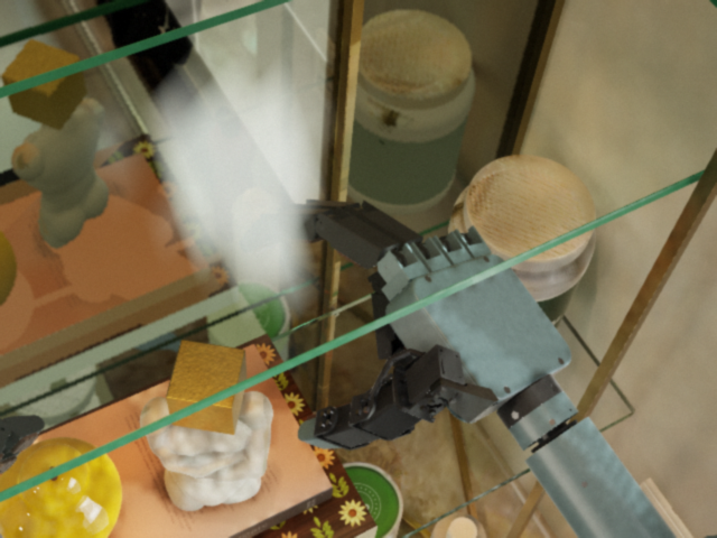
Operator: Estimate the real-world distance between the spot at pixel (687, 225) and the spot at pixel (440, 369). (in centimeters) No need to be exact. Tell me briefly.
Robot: Around 18 cm, point to point.
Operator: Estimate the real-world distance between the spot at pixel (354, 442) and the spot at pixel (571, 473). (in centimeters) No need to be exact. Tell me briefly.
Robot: Around 13 cm, point to point.
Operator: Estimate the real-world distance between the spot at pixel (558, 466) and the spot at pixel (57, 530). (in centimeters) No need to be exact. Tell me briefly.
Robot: Around 39 cm, point to point.
